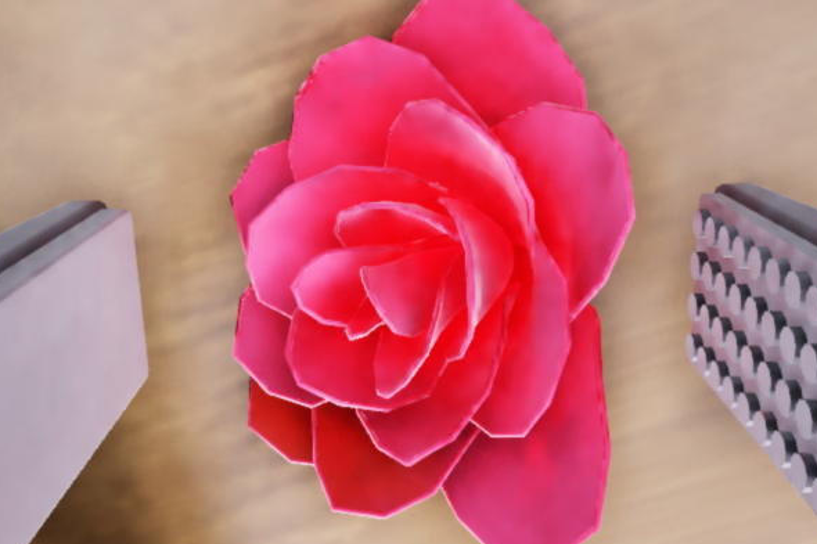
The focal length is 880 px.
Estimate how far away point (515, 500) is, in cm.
10.1
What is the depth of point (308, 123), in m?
0.098
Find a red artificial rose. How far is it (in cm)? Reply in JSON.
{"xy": [434, 283], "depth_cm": 9.3}
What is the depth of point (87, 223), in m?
0.090
